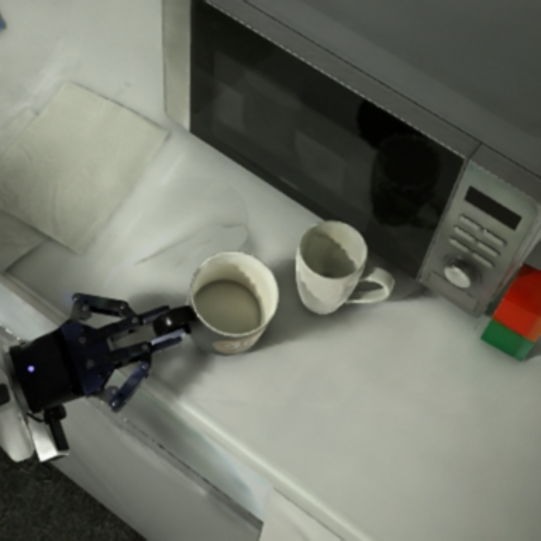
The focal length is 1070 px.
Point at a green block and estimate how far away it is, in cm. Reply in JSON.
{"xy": [521, 344], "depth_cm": 112.1}
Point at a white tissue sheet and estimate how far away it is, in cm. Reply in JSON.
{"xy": [110, 148], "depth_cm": 127.7}
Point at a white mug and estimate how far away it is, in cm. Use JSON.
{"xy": [341, 244], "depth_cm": 114.3}
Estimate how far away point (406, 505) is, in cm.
107.7
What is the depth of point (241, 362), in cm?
115.1
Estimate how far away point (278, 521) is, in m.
1.23
